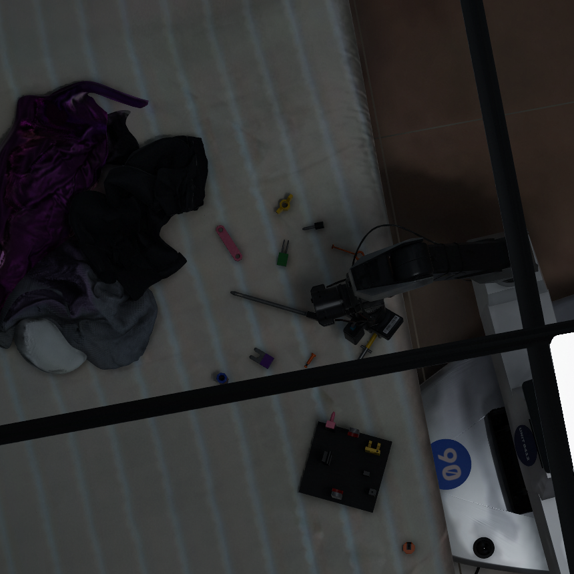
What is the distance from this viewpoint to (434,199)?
16.061 ft

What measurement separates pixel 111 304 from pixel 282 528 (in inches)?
20.88

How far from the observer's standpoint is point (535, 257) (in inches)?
171.77

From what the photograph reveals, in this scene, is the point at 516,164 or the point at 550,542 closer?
the point at 550,542

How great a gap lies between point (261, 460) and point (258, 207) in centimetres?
48.3

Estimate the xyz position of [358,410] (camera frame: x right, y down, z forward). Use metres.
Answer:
(0.134, 0.233, 4.421)

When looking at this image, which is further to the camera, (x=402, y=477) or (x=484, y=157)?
(x=484, y=157)

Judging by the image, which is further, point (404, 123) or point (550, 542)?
point (404, 123)

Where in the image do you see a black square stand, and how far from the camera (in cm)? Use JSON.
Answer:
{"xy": [352, 455], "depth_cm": 439.2}

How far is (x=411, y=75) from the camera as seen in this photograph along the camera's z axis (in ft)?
16.181

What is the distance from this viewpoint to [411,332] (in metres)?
4.861

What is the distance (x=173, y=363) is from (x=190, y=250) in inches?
8.60

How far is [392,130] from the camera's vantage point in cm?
491.8

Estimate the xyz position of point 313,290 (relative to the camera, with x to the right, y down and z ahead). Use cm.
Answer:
(4.8, 0.7, 426.3)

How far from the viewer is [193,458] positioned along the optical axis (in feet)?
14.502

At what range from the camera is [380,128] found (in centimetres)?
492.0

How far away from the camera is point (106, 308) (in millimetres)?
4364

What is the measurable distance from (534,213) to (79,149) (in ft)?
3.331
